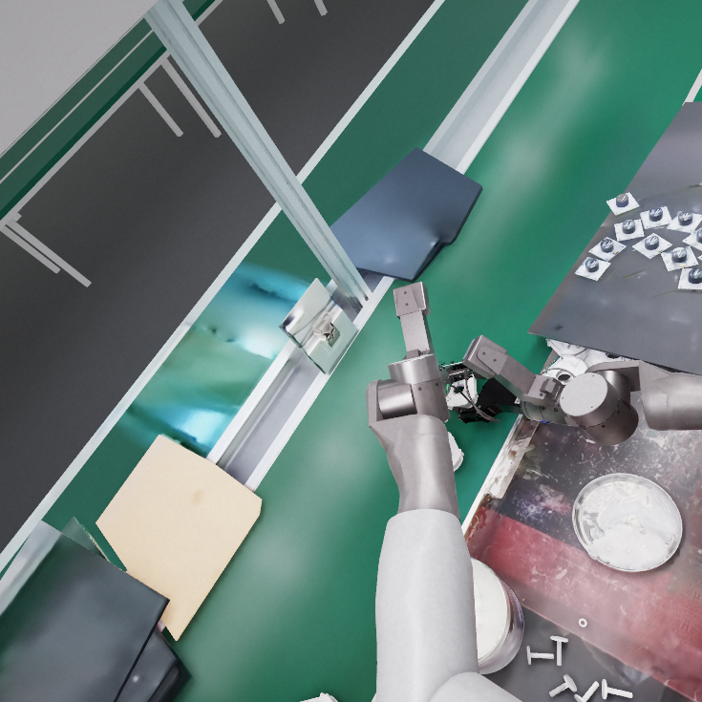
depth from camera for the domed module at pixel [699, 239]
Tell me briefly. Along the camera's viewing axis, the domed module at pixel [699, 239] is 839 millimetres out.
depth from camera for the dark gray board at pixel [153, 654]
Tell me briefly. Along the camera's viewing axis, the dark gray board at pixel [153, 654] is 910 millimetres out.
depth from camera for the spot at pixel [677, 290]
Tell me briefly. Along the camera's viewing axis, the spot at pixel [677, 290] is 813 millimetres out.
depth from camera for the dark gray sheet at pixel [602, 312]
Tell me briefly. Along the camera's viewing axis, the dark gray sheet at pixel [602, 312] is 847 millimetres out.
depth from camera for the spot at pixel [257, 671]
Tell me briefly. Along the camera's viewing axis, the spot at pixel [257, 671] is 841 millimetres out.
